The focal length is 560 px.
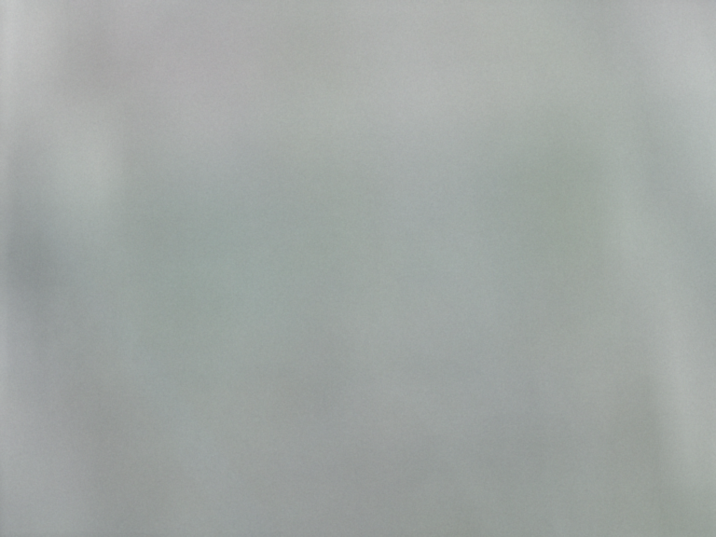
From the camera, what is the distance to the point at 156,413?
5.0cm

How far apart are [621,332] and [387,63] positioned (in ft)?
0.11

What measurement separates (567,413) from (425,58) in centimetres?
3.5

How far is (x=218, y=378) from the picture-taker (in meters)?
0.05

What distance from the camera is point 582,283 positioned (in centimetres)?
5.0

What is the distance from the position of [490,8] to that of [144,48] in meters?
0.03

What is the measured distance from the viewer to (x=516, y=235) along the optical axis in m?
0.05

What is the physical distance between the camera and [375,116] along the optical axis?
52mm

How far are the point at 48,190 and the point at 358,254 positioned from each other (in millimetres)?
30

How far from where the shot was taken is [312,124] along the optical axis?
0.05m

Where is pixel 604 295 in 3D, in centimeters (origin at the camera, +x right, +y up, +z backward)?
(2.2, -0.2, -5.0)

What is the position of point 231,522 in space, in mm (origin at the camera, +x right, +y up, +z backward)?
(-11, -22, -49)

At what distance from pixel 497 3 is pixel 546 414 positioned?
1.51 inches

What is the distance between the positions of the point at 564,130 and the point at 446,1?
0.02 m

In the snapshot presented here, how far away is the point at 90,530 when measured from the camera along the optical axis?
0.160 feet

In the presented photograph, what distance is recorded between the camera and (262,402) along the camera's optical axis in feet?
0.16

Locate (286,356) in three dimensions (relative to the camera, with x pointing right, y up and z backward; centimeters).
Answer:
(-0.6, -0.8, -5.0)

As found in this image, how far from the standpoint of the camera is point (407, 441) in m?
0.05
